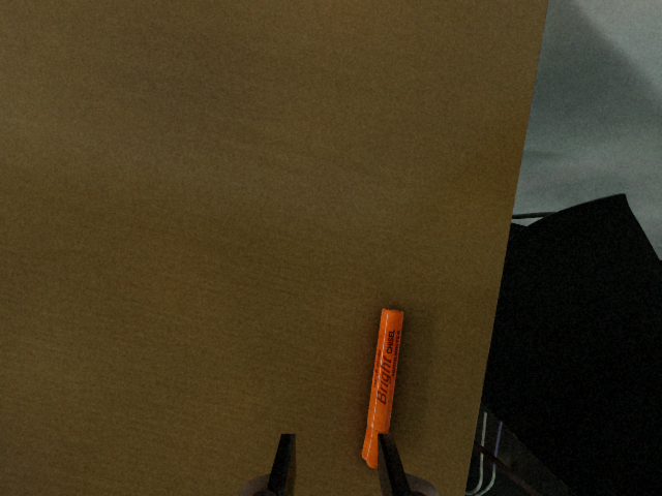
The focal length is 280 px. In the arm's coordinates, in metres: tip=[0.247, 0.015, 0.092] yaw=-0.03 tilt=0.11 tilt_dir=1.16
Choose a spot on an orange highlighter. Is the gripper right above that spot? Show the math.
Orange highlighter: at (396, 317)
Where the gripper would land: (330, 386)
Error right in the picture ≈ 0.053 m
Error up in the picture ≈ 0.060 m
Picture right, in the arm's axes = (cos(yaw), sin(yaw)) = (cos(-0.03), sin(-0.03)) = (1.000, -0.030)
Picture up, in the arm's axes = (-sin(yaw), cos(yaw)) = (0.030, 1.000)
Move = error right × picture right + error up × picture up = 0.053 × (1.000, -0.030) + 0.060 × (0.030, 1.000) = (0.055, 0.058) m
Target = tip + move = (0.247, 0.015) + (0.055, 0.058) = (0.302, 0.073) m
Length of the move = √(0.055² + 0.058²) = 0.080 m
Lined up (within 0.02 m)? 0.080 ≥ 0.02, so no
